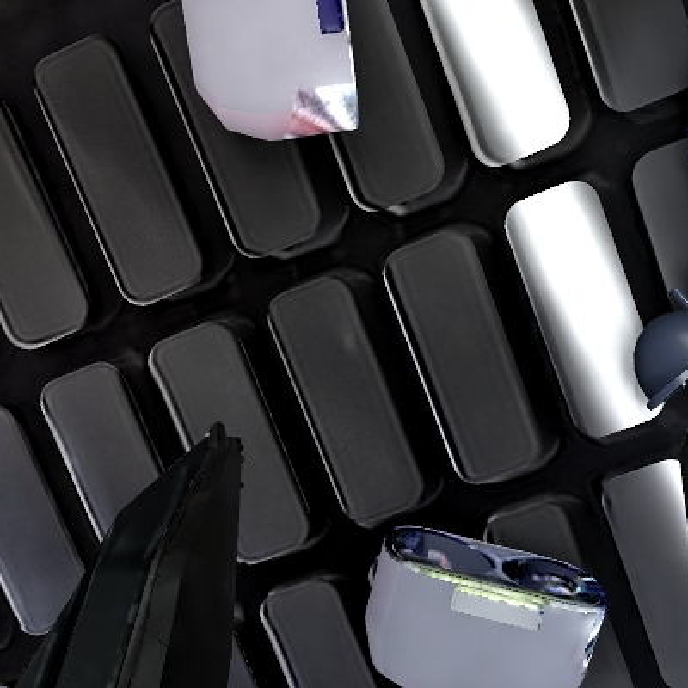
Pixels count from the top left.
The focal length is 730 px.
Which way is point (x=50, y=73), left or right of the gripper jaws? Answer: Left
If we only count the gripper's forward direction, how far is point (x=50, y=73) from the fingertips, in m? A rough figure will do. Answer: 0.10 metres
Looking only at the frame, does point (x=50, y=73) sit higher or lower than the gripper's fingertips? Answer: Higher
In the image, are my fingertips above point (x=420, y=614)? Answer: Yes
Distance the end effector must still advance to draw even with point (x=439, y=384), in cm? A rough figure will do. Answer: 5 centimetres
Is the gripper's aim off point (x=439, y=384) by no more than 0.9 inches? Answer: No
